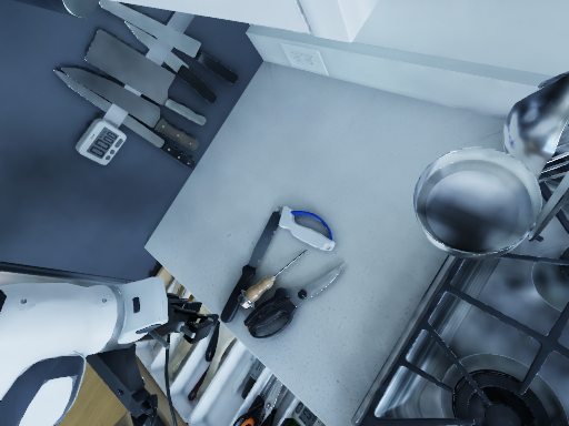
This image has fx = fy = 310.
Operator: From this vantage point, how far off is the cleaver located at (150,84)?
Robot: Somewhere near 66.1 centimeters.
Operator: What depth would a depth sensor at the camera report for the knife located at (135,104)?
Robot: About 65.5 centimeters from the camera.
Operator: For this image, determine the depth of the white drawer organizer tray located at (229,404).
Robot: Roughly 76.4 centimeters.
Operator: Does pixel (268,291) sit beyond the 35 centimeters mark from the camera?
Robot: yes
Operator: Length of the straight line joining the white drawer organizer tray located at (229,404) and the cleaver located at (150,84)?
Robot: I get 77.7 centimeters.
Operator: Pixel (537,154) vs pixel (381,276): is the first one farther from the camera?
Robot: no
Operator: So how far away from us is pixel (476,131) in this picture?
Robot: Estimated at 56.9 centimeters.
